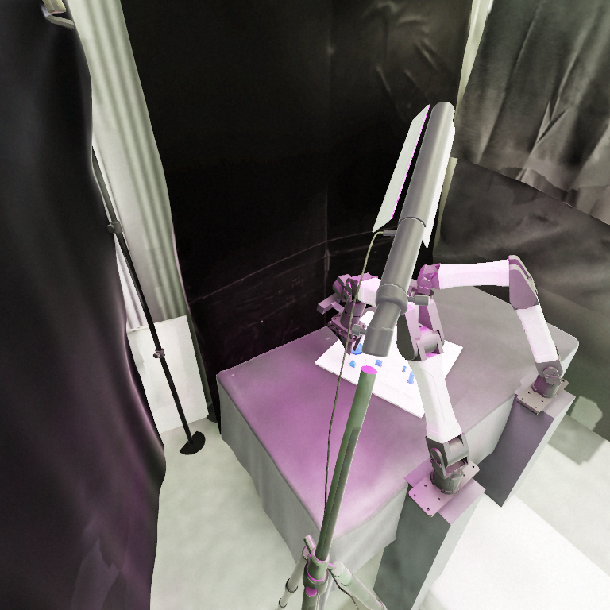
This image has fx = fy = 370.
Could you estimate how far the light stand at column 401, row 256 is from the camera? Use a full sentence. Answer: From the lens, the light stand at column 401, row 256 is about 0.57 metres away.
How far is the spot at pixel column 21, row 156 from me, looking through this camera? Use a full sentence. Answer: In camera coordinates, the spot at pixel column 21, row 156 has a depth of 0.79 metres.
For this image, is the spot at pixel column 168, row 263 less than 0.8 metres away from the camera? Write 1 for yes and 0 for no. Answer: 0
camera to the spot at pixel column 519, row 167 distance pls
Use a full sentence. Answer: The spot at pixel column 519, row 167 lies at roughly 1.81 metres from the camera.
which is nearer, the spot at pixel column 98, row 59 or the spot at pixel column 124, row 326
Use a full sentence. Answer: Of the spot at pixel column 98, row 59 and the spot at pixel column 124, row 326, nearest the camera position is the spot at pixel column 98, row 59.
